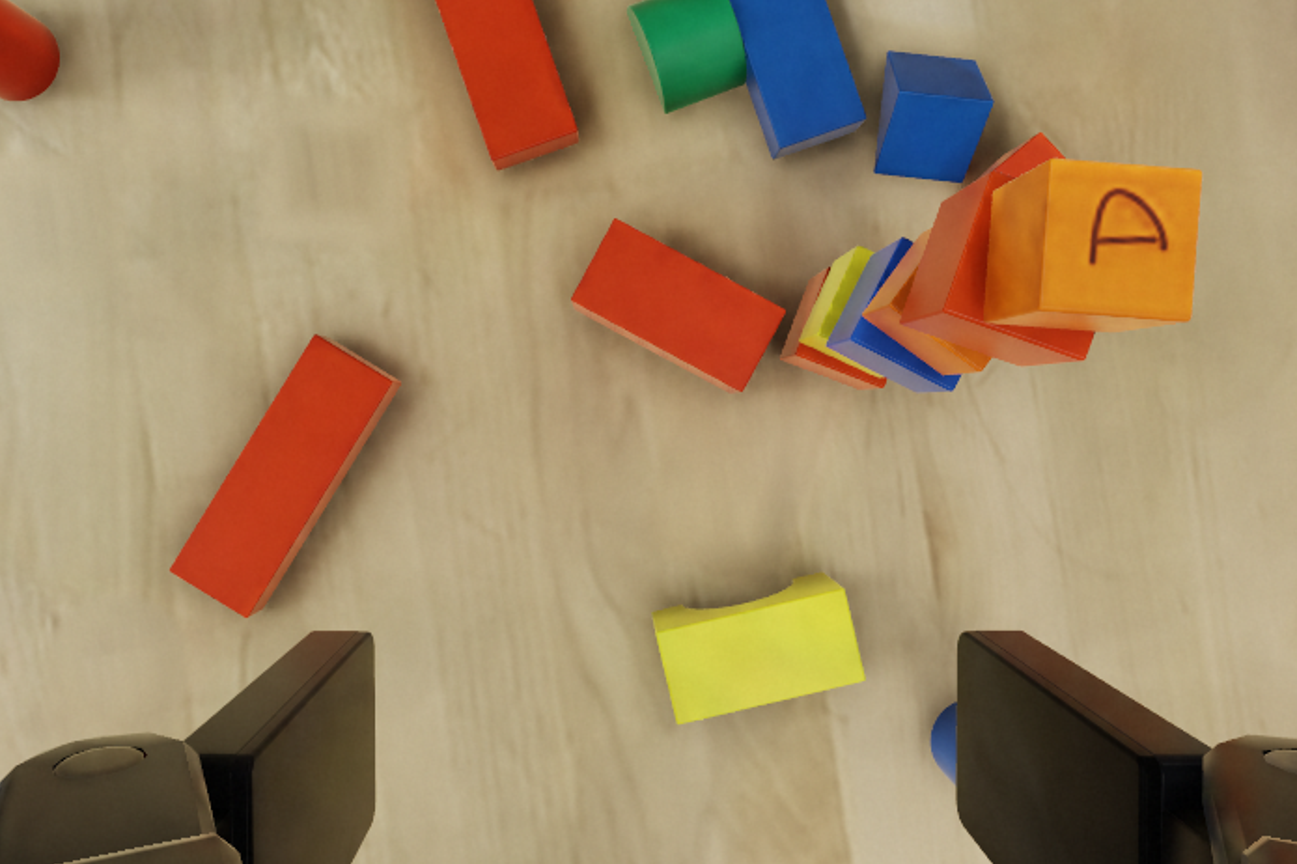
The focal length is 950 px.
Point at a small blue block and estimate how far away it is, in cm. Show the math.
Pixel: (945, 125)
Edges: (929, 178), (942, 56)
Span in pixels = √((942 - 929)² + (178 - 56)²) = 123 px
Actual span ≈ 4.1 cm
Depth = focal length × actual span / span in pixels = 950 × 4.1 / 123 = 31.7 cm
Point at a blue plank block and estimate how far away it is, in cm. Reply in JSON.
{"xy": [801, 101], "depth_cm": 30.6}
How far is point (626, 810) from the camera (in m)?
0.32
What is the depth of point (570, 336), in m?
0.32
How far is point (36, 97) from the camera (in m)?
0.32
